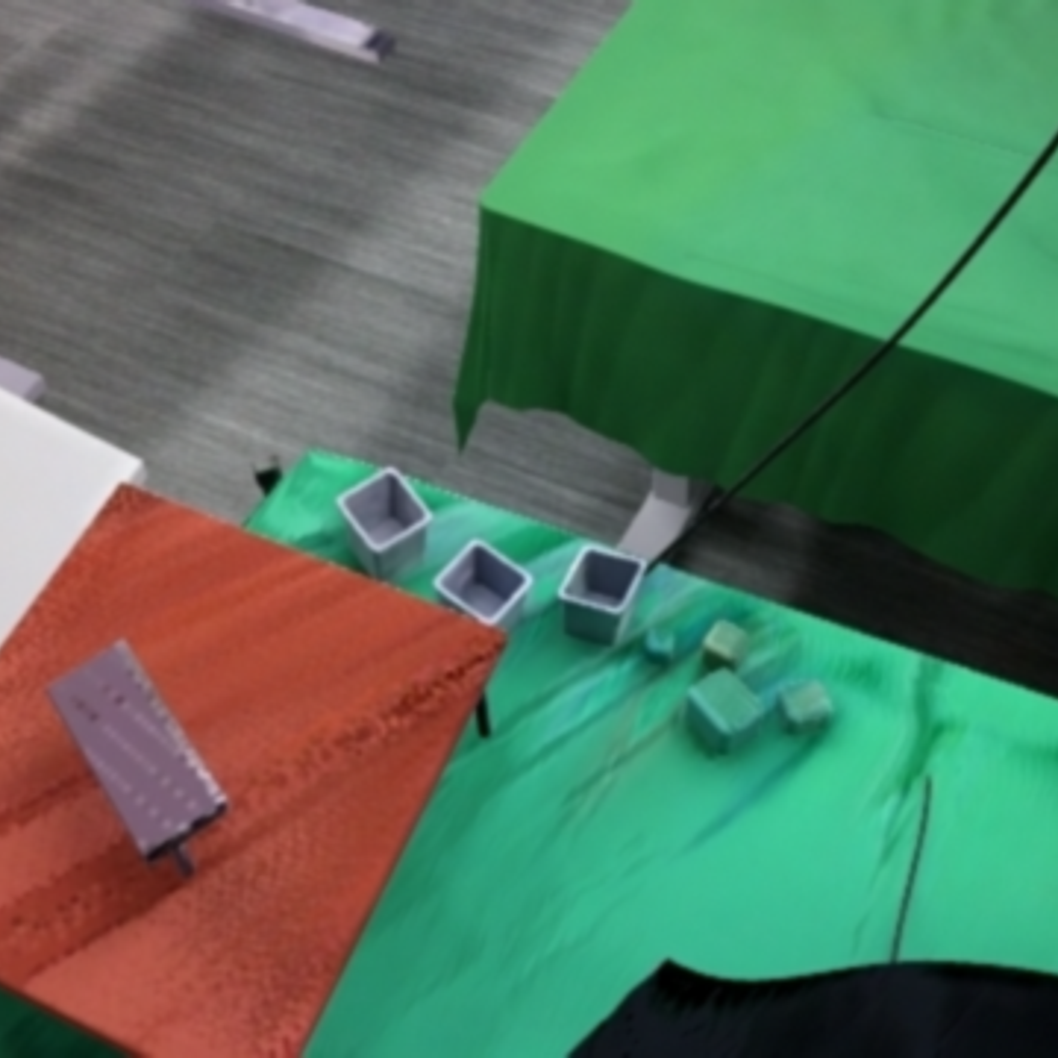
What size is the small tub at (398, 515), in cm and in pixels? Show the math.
Real size ≈ 7.0 cm
Edge pixels: (361, 482), (414, 569)
Size in pixels = √((414 - 361)² + (569 - 482)²) = 102 px
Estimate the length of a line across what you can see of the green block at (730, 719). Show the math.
Real size ≈ 4.9 cm
Edge pixels: (696, 681), (749, 740)
Size in pixels = √((749 - 696)² + (740 - 681)²) = 79 px
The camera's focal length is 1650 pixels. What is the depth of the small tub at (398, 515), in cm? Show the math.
Depth = focal length · real size / size in pixels = 1650 · 7.0 / 102 = 113.2 cm
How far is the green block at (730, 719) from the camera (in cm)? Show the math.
Depth = focal length · real size / size in pixels = 1650 · 4.9 / 79 = 102.3 cm
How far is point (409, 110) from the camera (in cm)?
274.5
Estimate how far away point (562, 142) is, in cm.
157.9
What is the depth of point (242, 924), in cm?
89.5
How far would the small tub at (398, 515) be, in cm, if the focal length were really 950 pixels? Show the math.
Depth = focal length · real size / size in pixels = 950 · 7.0 / 102 = 65.2 cm
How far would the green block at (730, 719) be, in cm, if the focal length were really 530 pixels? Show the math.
Depth = focal length · real size / size in pixels = 530 · 4.9 / 79 = 32.9 cm
